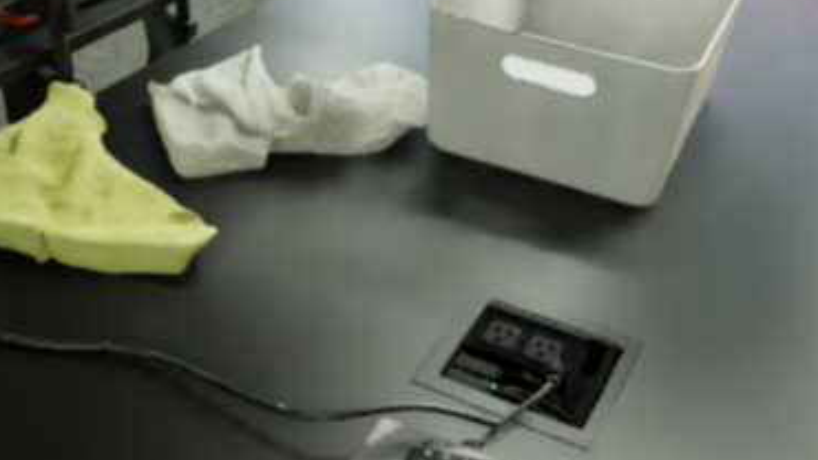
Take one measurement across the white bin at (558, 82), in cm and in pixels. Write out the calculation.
Real size ~ 31.3 cm
Edge pixels: (429, 9), (709, 90)
Size in the image = sqrt((709 - 429)**2 + (90 - 9)**2) = 291 px
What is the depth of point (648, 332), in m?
0.978
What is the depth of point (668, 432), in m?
0.874
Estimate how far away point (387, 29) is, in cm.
146.6
